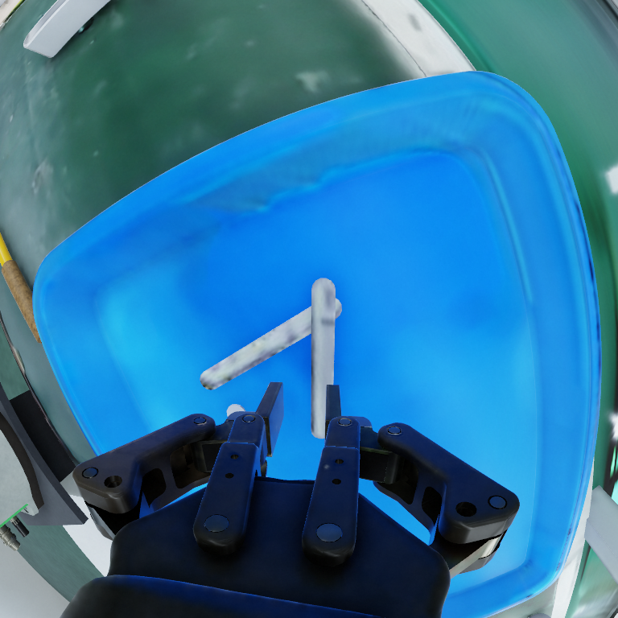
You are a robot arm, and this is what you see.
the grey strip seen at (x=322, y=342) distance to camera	17.2 cm.
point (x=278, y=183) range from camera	15.0 cm.
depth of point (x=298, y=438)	19.0 cm.
